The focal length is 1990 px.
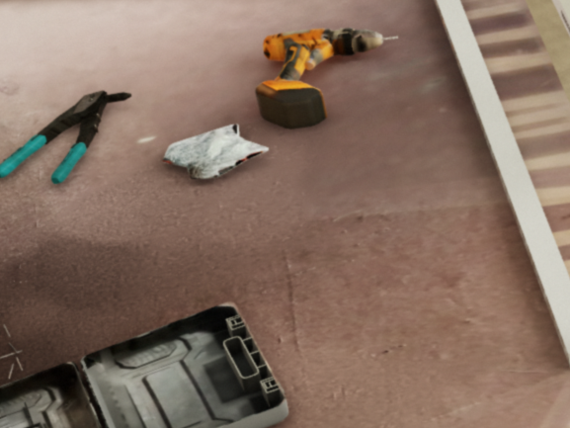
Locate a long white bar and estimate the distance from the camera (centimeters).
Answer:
[569, 319], 272.4 centimeters

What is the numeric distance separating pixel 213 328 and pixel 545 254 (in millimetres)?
488

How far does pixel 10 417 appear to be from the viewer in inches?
110.35

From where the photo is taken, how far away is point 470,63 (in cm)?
334.2

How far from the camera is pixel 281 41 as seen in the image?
3482 millimetres

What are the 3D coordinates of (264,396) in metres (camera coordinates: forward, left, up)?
(2.734, 0.029, -0.250)

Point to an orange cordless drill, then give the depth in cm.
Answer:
(305, 47), 346.0 cm

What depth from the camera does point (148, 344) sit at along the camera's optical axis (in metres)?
2.87

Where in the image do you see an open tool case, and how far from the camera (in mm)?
[136, 382], 2818 mm

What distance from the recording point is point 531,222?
292.8cm

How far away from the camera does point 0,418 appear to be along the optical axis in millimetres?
2805

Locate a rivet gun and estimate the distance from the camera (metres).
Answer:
[90,113], 3.456 metres

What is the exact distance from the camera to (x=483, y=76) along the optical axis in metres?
3.30

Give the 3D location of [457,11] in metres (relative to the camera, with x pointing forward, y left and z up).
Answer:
(3.501, -0.304, 0.356)

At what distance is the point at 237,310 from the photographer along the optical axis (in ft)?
9.41

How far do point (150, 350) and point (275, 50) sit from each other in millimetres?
803
